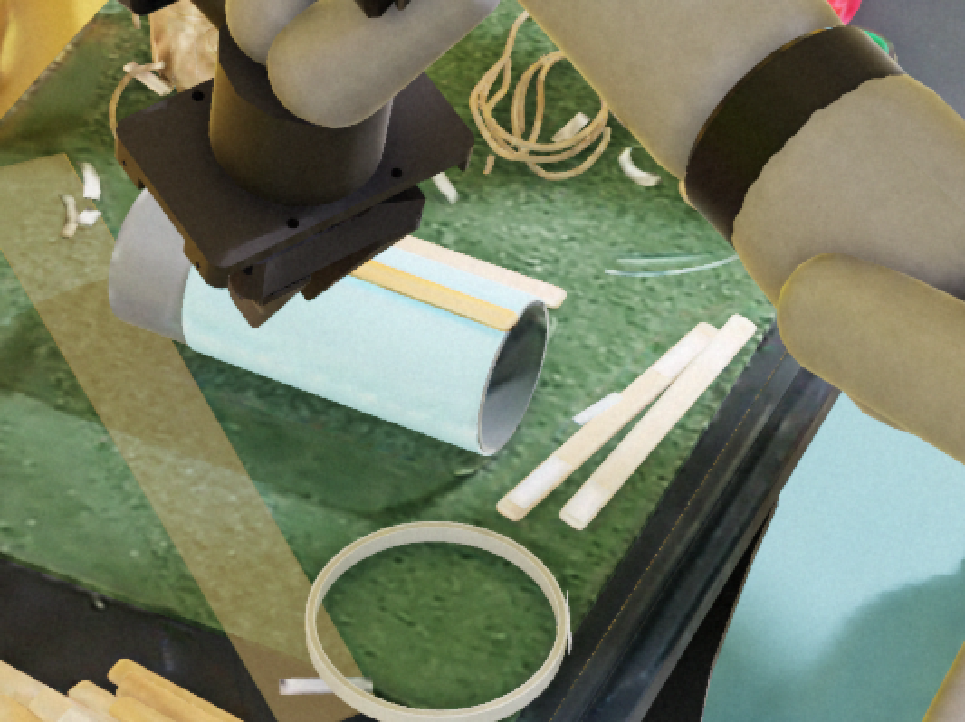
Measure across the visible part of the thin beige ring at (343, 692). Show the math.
Physical size ≈ 9.5 cm
Edges: (306, 622), (568, 622)
Size in pixels = 568 - 306 = 262 px
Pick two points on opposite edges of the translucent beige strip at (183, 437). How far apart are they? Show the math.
Physical size ≈ 4.1 cm
Edges: (130, 468), (217, 419)
Size in pixels = √((217 - 130)² + (468 - 419)²) = 100 px
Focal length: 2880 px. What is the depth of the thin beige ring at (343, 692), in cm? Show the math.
Depth = focal length × physical size / size in pixels = 2880 × 9.5 / 262 = 104.4 cm
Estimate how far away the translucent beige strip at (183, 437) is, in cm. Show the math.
Depth = focal length × physical size / size in pixels = 2880 × 4.1 / 100 = 118.1 cm
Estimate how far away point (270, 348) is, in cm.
110.3
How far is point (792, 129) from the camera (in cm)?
72.2
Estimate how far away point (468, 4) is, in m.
0.848
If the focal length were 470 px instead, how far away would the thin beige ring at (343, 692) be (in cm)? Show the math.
Depth = focal length × physical size / size in pixels = 470 × 9.5 / 262 = 17.0 cm
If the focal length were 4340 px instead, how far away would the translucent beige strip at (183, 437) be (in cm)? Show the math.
Depth = focal length × physical size / size in pixels = 4340 × 4.1 / 100 = 177.9 cm
